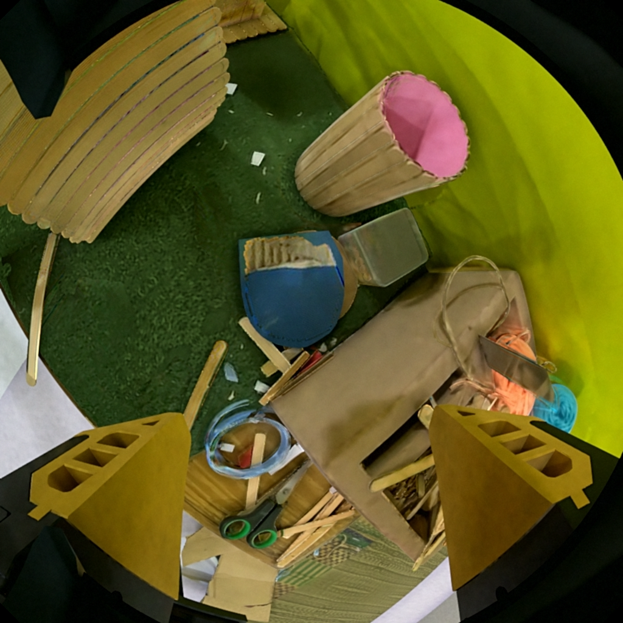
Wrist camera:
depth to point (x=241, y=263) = 19.0 cm.
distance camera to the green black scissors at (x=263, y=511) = 21.5 cm.
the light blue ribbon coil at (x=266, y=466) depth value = 21.7 cm.
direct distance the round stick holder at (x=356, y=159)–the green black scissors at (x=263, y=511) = 27.3 cm.
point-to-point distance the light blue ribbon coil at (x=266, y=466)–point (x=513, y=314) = 23.2 cm.
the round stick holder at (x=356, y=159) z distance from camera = 13.3 cm.
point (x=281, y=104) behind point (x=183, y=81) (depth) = 10.1 cm.
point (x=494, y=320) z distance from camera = 17.0 cm.
